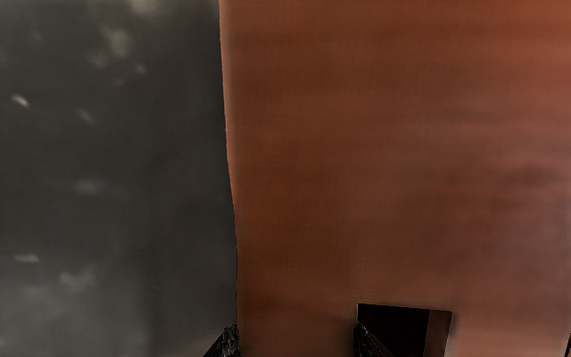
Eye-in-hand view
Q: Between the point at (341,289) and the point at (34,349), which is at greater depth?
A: the point at (34,349)
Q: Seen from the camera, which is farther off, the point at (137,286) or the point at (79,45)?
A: the point at (137,286)
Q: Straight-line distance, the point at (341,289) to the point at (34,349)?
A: 0.181 metres
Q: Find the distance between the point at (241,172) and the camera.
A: 0.061 metres
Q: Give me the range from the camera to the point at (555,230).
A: 0.063 metres
